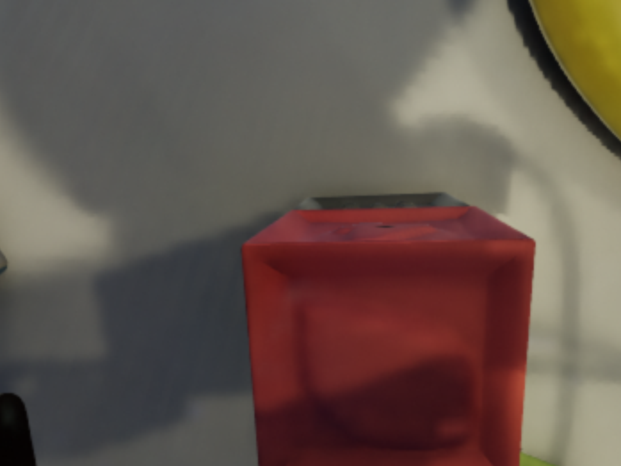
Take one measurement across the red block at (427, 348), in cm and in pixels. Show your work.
Actual span: about 5.3 cm
Endpoints: (249, 352), (528, 347)
Apparent span = sqrt((528 - 249)^2 + (352 - 347)^2) = 279 px
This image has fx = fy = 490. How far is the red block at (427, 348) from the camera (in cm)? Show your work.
Distance = focal length * actual span / apparent span = 490 * 5.3 / 279 = 9.3 cm
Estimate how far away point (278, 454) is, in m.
0.10
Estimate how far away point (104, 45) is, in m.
0.18
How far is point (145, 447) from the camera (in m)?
0.22
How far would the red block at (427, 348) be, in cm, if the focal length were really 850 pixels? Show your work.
Distance = focal length * actual span / apparent span = 850 * 5.3 / 279 = 16.1 cm
